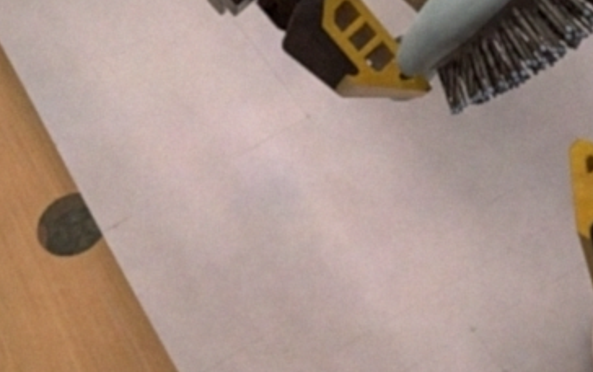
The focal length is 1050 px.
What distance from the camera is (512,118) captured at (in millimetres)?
648

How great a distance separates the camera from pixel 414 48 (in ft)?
1.137

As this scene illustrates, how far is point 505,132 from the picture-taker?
64.3 centimetres

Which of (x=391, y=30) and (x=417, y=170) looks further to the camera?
(x=391, y=30)

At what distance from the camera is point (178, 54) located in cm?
71.7

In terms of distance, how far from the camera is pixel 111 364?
0.620 m

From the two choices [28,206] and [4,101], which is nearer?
[28,206]

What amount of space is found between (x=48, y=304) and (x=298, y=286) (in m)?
0.162

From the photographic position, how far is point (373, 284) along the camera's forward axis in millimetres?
601

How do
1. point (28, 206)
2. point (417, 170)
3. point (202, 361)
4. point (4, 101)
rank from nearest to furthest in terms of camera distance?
point (202, 361) < point (417, 170) < point (28, 206) < point (4, 101)

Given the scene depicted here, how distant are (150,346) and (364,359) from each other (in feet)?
0.432

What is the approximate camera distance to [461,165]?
63.6 cm

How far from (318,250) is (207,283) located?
68 mm

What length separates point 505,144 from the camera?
0.639 metres

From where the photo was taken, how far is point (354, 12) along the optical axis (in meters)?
0.429

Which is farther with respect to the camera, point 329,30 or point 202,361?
point 202,361

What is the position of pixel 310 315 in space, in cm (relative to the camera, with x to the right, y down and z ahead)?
(0.8, 7.4, 59.7)

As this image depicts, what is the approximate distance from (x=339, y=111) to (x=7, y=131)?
238 millimetres

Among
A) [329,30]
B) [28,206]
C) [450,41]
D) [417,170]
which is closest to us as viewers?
[450,41]

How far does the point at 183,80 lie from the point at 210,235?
12.5 centimetres

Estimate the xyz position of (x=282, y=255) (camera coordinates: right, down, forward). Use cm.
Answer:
(-0.8, 4.1, 62.1)

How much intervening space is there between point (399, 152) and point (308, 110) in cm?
6.9

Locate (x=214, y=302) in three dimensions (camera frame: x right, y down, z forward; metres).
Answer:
(-0.048, 0.068, 0.610)
